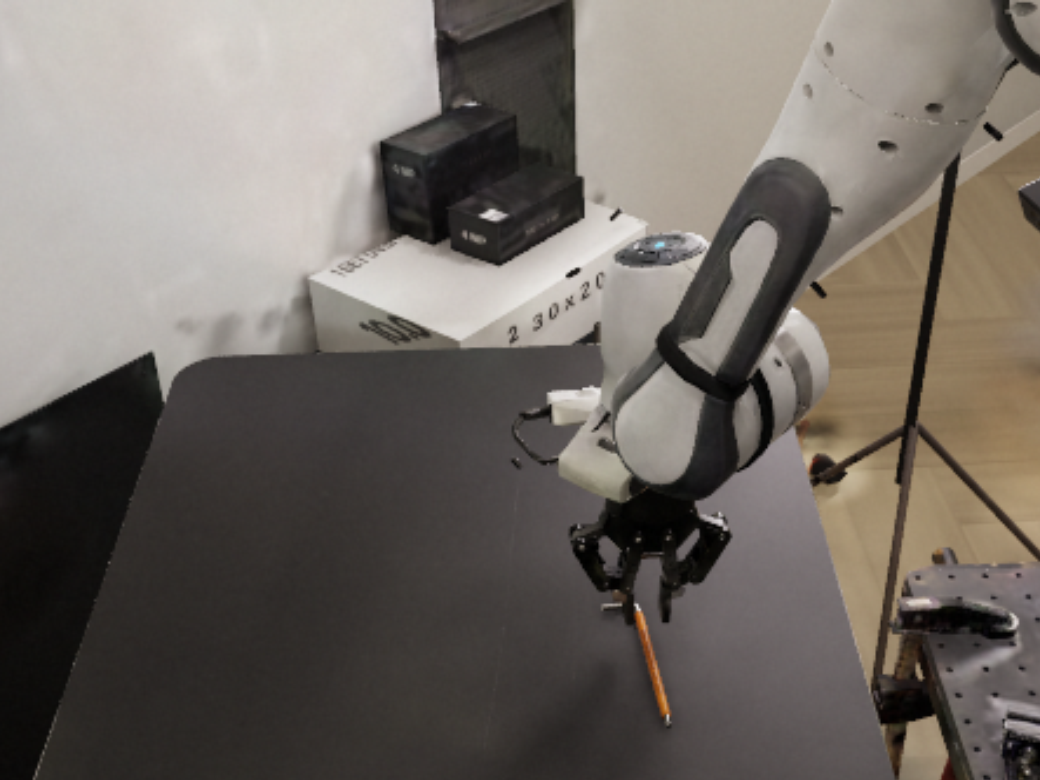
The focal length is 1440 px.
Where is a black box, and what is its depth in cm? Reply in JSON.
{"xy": [515, 219], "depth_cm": 209.7}
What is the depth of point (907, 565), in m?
2.529
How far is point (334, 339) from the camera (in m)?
2.144
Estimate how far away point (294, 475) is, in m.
1.502
